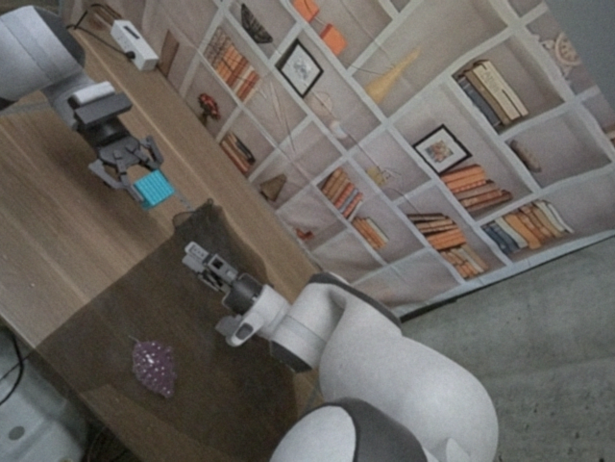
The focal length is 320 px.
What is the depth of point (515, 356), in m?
0.87
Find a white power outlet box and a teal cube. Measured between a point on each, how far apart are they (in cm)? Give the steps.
White power outlet box: at (122, 33), depth ≈ 98.3 cm
Teal cube: at (155, 183), depth ≈ 63.1 cm
Difference in the image plane ≈ 57.6 cm
Depth difference = 98.3 - 63.1 = 35.2 cm
Distance = sqrt(difference in the image plane^2 + depth difference^2) = sqrt(57.6^2 + 35.2^2) = 67.5 cm
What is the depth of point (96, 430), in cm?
123.5
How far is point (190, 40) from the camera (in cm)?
94.8
